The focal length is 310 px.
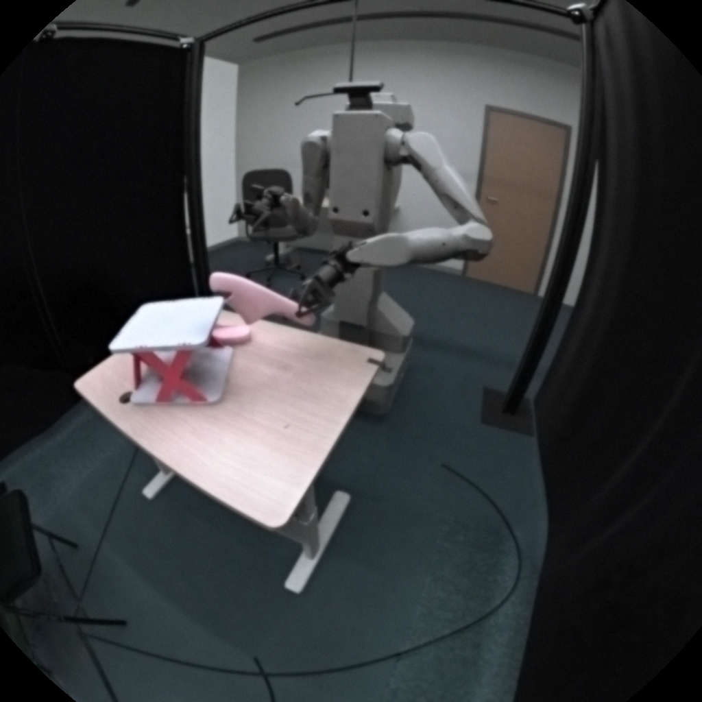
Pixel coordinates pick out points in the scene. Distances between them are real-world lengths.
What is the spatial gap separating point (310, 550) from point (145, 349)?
73.3 cm

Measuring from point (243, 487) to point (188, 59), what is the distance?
2.24 m

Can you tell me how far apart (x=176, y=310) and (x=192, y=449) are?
1.199 ft

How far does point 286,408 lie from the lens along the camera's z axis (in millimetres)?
692

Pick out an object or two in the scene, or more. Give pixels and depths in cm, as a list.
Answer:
- folding chair (72, 545): 66.6 cm
- shoe rack (195, 370): 76.5 cm

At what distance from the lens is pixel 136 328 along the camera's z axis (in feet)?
2.07

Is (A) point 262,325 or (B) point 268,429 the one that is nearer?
(B) point 268,429

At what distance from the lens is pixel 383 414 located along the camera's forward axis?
144.8 centimetres

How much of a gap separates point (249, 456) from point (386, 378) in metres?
0.90

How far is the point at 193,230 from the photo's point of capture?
1.73 meters

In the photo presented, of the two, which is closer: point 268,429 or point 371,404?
point 268,429

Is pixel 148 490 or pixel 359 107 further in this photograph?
pixel 148 490

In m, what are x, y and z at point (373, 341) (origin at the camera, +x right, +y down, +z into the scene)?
(0.115, -0.048, 1.576)

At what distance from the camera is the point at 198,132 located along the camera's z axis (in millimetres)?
1387

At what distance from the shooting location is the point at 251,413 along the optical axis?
2.201 ft

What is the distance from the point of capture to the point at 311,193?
124.3 centimetres

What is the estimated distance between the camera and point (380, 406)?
1.41 m

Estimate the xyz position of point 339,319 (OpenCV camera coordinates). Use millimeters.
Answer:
(-51, -144, 1381)
